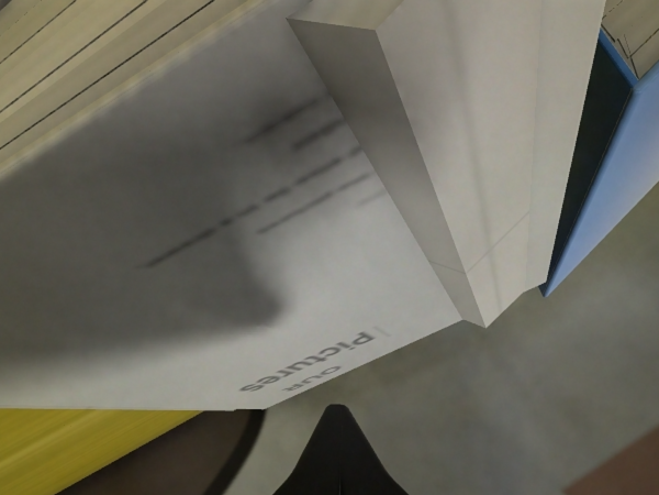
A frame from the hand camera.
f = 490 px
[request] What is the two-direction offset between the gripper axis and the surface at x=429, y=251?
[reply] Right: 2.3 cm and up: 3.4 cm
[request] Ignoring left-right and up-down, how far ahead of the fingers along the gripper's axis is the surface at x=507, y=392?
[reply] 11.2 cm
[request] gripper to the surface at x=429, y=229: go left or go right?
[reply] Right
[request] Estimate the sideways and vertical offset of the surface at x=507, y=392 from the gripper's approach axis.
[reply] Right: 8.8 cm and down: 7.9 cm
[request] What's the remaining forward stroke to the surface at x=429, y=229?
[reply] 0.8 cm
